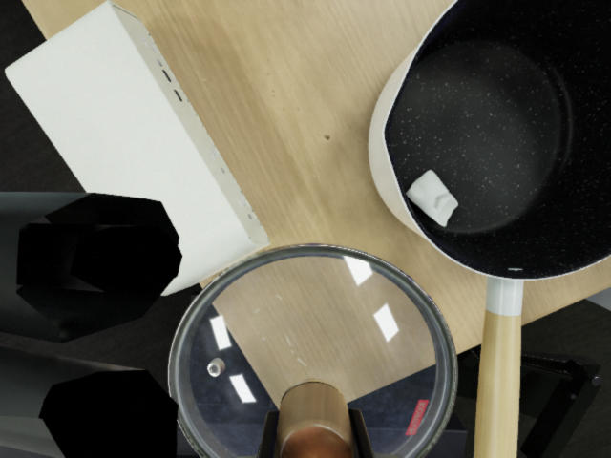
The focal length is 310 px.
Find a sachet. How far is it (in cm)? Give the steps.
Position in the image: (438, 207)
Opposite edges: (416, 180), (451, 214)
Size in the image = √((451 - 416)² + (214 - 180)²) = 49 px
Real size ≈ 3.8 cm
Distance from the camera = focal length · real size / size in the image = 310 · 3.8 / 49 = 24.0 cm
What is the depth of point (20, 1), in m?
0.863
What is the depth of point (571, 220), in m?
0.211
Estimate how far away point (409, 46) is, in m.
0.226
